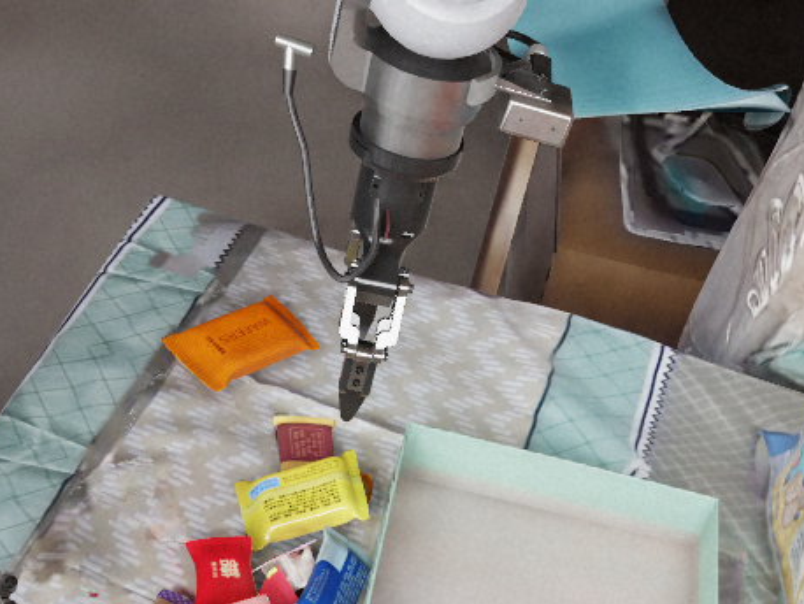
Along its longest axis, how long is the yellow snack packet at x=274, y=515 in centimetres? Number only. 8.3
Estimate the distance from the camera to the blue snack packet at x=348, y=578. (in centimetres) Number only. 104.3
